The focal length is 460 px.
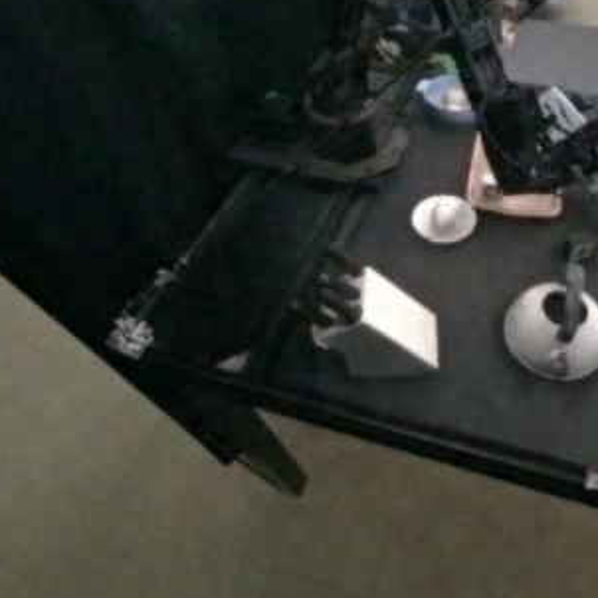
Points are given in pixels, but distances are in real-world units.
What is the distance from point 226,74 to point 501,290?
1.903 ft

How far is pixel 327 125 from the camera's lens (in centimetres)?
69.8

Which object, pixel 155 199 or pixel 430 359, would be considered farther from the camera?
pixel 155 199

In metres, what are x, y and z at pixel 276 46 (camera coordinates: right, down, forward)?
(-0.037, -0.470, 0.847)

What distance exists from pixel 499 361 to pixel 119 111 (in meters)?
0.527

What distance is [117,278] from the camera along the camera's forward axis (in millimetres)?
651

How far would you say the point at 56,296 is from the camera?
573 millimetres

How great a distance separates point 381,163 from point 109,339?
441 millimetres

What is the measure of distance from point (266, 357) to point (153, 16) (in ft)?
1.511

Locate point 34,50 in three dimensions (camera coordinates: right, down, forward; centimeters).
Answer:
(-22.6, -22.8, 46.9)

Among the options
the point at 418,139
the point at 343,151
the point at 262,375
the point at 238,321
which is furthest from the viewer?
the point at 418,139

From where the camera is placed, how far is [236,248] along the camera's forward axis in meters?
0.741

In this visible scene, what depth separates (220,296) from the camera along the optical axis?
0.696 metres

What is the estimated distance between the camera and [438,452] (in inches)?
19.94

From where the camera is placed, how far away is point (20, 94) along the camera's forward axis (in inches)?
18.73

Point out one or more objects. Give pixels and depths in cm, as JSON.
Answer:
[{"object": "knife block", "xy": [400, 323], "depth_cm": 50.5}, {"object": "kettle", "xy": [571, 317], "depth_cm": 42.7}]

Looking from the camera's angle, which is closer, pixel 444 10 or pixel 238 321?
pixel 444 10

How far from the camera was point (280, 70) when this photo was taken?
0.895m
